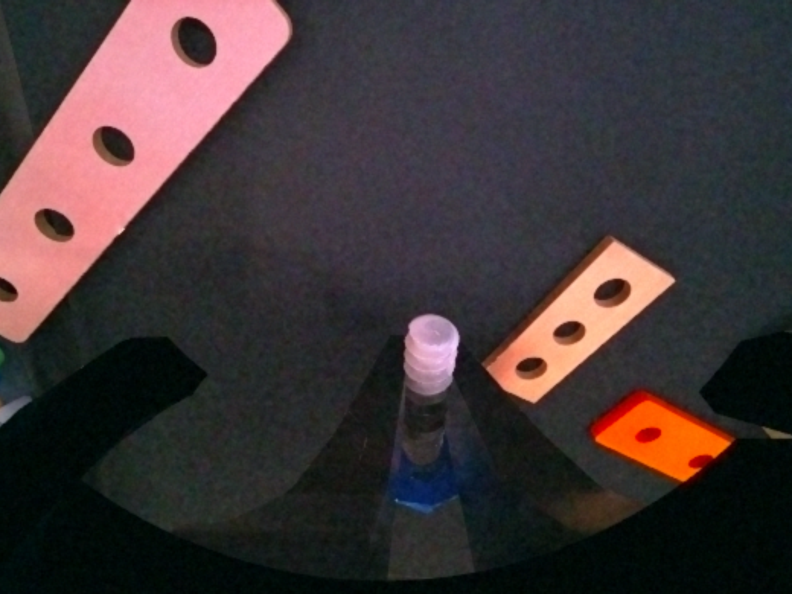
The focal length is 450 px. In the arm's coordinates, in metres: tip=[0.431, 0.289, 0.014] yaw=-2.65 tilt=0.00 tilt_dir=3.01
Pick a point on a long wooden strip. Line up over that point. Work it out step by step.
Long wooden strip: pixel (145, 87)
Spot straight below the gripper: (410, 277)
Error right in the image ≈ -0.071 m
Error up in the image ≈ 0.061 m
Image right, in the arm's axes = (cos(yaw), sin(yaw)) = (cos(-2.65), sin(-2.65)) = (-0.882, -0.472)
Image up, in the arm's axes = (-sin(yaw), cos(yaw)) = (0.472, -0.882)
Move = error right · image right + error up · image up = -0.071 · (-0.882, -0.472) + 0.061 · (0.472, -0.882) = (0.091, -0.020) m
New position = tip + move = (0.431, 0.289) + (0.091, -0.020) = (0.522, 0.269) m
Distance to move = √(0.091² + (-0.020)²) = 0.093 m
Lined up before the move (within 0.02 m)? 0.093 ≥ 0.02, so no
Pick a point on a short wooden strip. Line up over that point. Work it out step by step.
Short wooden strip: pixel (584, 303)
Spot straight below the gripper: (410, 277)
Error right in the image ≈ 0.059 m
Error up in the image ≈ -0.008 m
Image right, in the arm's axes = (cos(yaw), sin(yaw)) = (cos(-2.65), sin(-2.65)) = (-0.882, -0.472)
Image up, in the arm's axes = (-sin(yaw), cos(yaw)) = (0.472, -0.882)
Move = error right · image right + error up · image up = 0.059 · (-0.882, -0.472) + (-0.008) · (0.472, -0.882) = (-0.056, -0.021) m
New position = tip + move = (0.431, 0.289) + (-0.056, -0.021) = (0.375, 0.268) m
Distance to move = √((-0.056)² + (-0.021)²) = 0.060 m
Lined up before the move (within 0.02 m)? 0.060 ≥ 0.02, so no
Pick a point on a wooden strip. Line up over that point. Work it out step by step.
Wooden strip: pixel (683, 437)
Spot straight below the gripper: (410, 277)
Error right in the image ≈ 0.122 m
Error up in the image ≈ -0.080 m
Image right, in the arm's axes = (cos(yaw), sin(yaw)) = (cos(-2.65), sin(-2.65)) = (-0.882, -0.472)
Image up, in the arm's axes = (-sin(yaw), cos(yaw)) = (0.472, -0.882)
Move = error right · image right + error up · image up = 0.122 · (-0.882, -0.472) + (-0.080) · (0.472, -0.882) = (-0.145, 0.013) m
New position = tip + move = (0.431, 0.289) + (-0.145, 0.013) = (0.286, 0.302) m
Distance to move = √((-0.145)² + 0.013²) = 0.146 m
Lined up before the move (within 0.02 m)? 0.146 ≥ 0.02, so no
